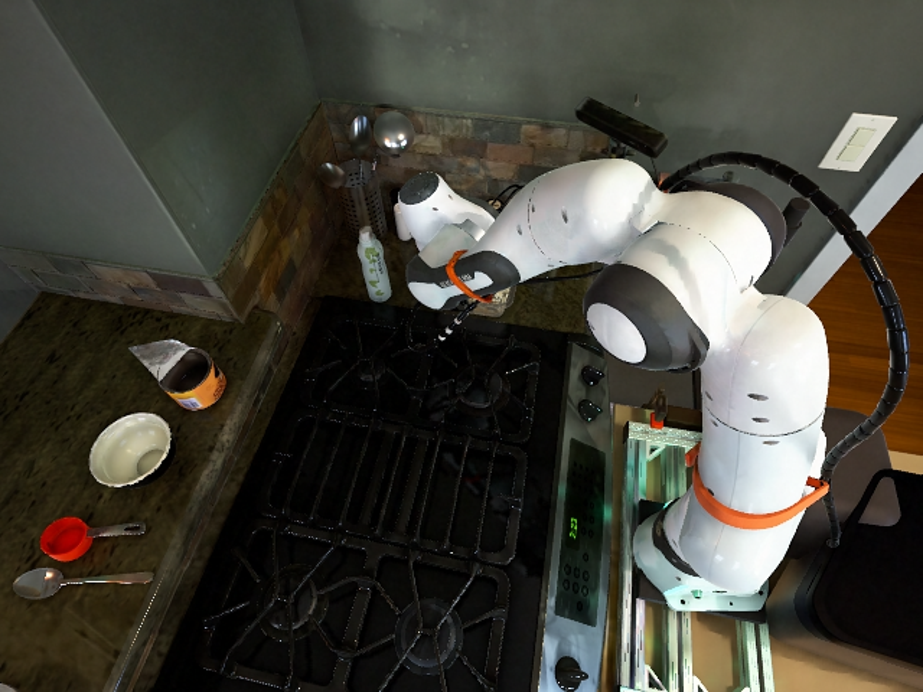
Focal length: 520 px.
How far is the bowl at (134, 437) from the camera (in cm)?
78.7
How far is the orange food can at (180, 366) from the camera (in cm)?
83.7
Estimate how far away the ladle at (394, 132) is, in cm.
104.0
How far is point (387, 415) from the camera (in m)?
1.002
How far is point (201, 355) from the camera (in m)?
0.868
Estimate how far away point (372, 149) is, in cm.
120.7
